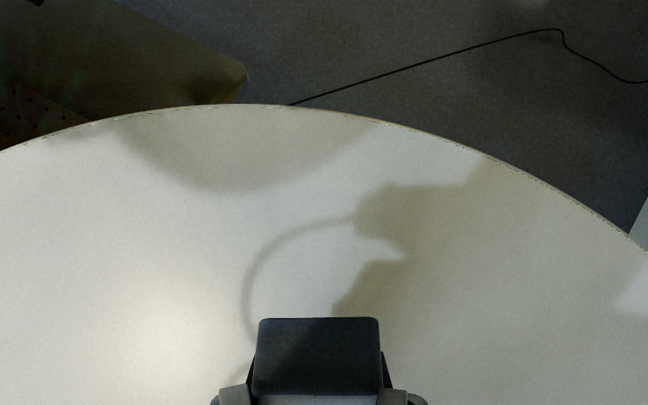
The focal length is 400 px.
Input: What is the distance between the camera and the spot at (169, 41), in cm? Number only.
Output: 54.0
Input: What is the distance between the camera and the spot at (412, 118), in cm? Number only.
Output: 145.6
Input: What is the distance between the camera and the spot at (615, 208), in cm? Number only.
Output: 139.6
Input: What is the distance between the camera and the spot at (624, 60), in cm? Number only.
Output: 148.8
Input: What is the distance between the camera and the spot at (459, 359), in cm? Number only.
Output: 28.1
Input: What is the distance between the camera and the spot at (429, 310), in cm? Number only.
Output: 28.6
